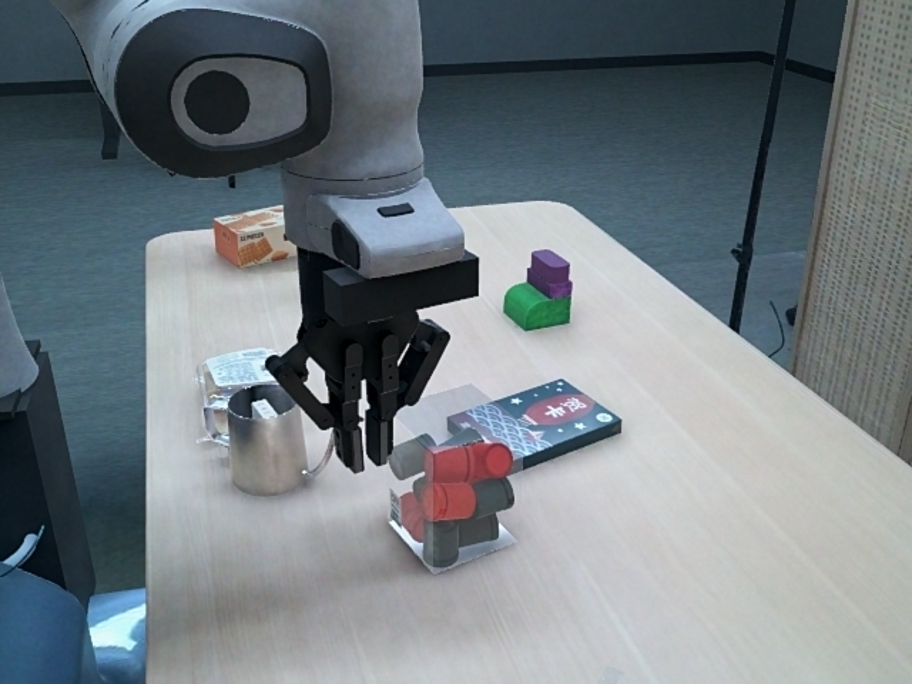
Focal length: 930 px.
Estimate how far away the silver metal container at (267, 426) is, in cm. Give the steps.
Physical size ≈ 10.1 cm
Opposite edges: (247, 387), (297, 485)
Size in pixels = sqrt((297 - 247)^2 + (485 - 387)^2) = 110 px
Depth = focal length * physical size / size in pixels = 930 * 10.1 / 110 = 85.4 cm
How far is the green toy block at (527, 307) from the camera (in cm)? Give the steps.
Physical size ≈ 8.6 cm
Opposite edges: (503, 307), (569, 307)
Size in pixels = 569 - 503 = 66 px
Depth = focal length * physical size / size in pixels = 930 * 8.6 / 66 = 121.2 cm
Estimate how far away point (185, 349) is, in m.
1.093
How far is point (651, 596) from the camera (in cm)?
72.1
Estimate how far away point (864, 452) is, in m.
0.906
